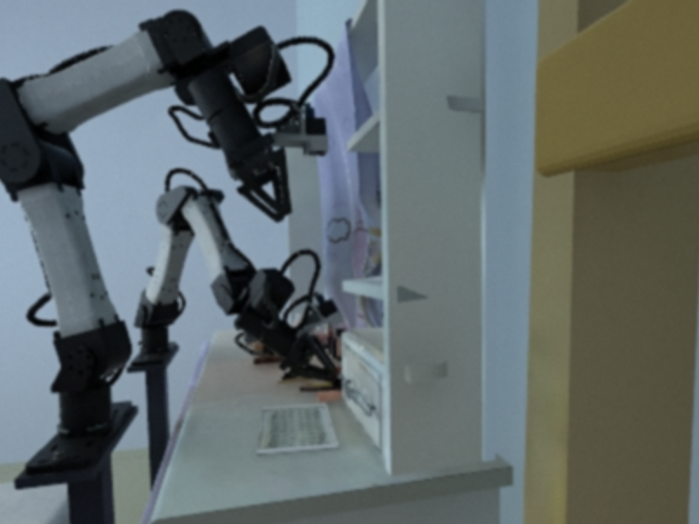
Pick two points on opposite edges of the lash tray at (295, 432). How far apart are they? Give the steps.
True span ≈ 10.4 cm
Edge pixels: (258, 431), (332, 426)
Apparent span = √((332 − 258)² + (431 − 426)²) = 74 px
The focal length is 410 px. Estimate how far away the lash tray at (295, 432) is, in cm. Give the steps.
Distance = focal length × true span / apparent span = 410 × 10.4 / 74 = 57.6 cm
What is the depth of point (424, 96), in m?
0.453
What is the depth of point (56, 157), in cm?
53.4
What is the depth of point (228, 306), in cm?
75.0
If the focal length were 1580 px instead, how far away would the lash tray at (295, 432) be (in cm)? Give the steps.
Distance = focal length × true span / apparent span = 1580 × 10.4 / 74 = 222.1 cm
